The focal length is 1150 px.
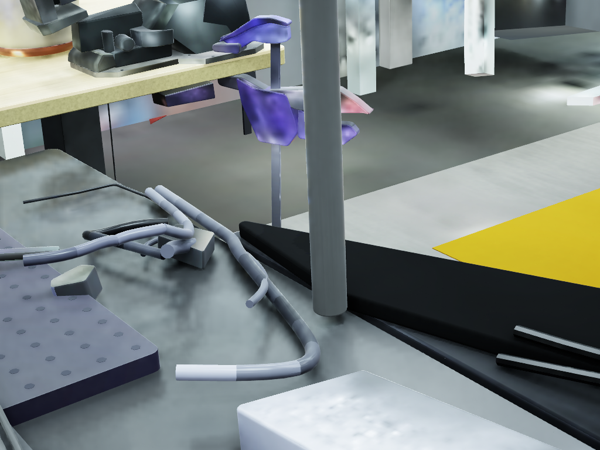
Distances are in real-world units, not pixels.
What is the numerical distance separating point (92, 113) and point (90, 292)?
850mm

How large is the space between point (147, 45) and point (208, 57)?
0.232 feet

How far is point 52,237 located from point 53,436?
0.320 metres

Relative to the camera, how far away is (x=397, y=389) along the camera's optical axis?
25.53 inches

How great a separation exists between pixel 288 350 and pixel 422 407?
155 millimetres

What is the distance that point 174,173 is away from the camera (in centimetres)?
317.9

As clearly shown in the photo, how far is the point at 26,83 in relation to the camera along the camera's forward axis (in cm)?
128.2

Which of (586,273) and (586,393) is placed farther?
(586,273)

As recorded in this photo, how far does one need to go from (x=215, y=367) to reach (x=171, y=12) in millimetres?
710

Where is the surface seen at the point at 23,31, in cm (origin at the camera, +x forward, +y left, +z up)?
(137.4, 33.2, 23.1)

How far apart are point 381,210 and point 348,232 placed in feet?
0.519

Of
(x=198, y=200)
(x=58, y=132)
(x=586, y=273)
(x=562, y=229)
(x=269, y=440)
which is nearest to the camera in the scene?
(x=269, y=440)

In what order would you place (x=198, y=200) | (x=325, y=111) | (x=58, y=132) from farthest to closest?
(x=198, y=200) > (x=58, y=132) > (x=325, y=111)

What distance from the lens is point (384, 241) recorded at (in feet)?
8.835

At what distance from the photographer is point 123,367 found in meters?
0.734

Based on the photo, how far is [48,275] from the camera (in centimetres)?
87.2

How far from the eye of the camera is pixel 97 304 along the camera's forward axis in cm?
81.7

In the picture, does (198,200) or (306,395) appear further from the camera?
(198,200)

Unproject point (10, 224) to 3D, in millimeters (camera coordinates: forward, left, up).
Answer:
(1012, 255, 1)

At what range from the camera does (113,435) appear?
682 millimetres

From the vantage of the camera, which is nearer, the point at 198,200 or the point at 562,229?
the point at 562,229

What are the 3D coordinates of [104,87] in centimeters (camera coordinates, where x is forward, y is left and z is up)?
(126.3, 21.6, 15.1)

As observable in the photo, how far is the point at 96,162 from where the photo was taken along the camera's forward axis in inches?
65.89
